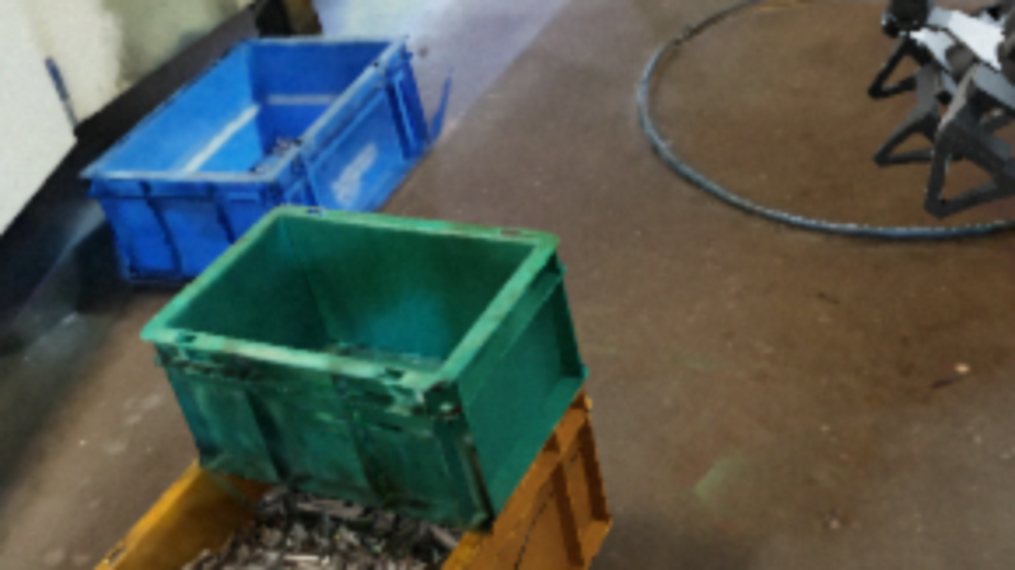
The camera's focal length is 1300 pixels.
What's the physical length of the green plastic crate located at x=351, y=375? Measure in meters.
~0.369 m
For this image, determine the depth of the yellow plastic crate located at x=201, y=501. Measure in meters.
~1.151 m
How wide is the green plastic crate located at x=351, y=375? Measure in meters.
~0.254 m
From where this photo was taken, how far away is the blue plastic crate located at x=180, y=222? Measure in meters.
~1.734 m
What is the Euclidean distance between the yellow plastic crate located at x=201, y=501 and the blue plastic crate located at x=180, y=222? Measure in meters.
~0.647 m
